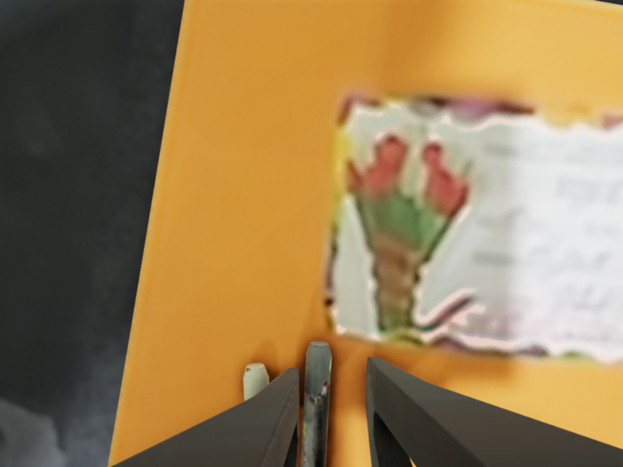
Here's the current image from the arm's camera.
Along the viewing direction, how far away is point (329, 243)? 124 millimeters.
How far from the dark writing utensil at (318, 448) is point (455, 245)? 63 millimeters.
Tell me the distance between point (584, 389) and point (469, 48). 94 millimeters.
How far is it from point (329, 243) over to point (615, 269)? 75 millimeters.
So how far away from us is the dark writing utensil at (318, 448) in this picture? 121 millimeters.
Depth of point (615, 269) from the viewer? 124 millimeters.
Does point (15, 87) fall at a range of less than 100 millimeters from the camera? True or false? False.
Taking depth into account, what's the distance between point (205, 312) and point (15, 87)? 127 millimeters.
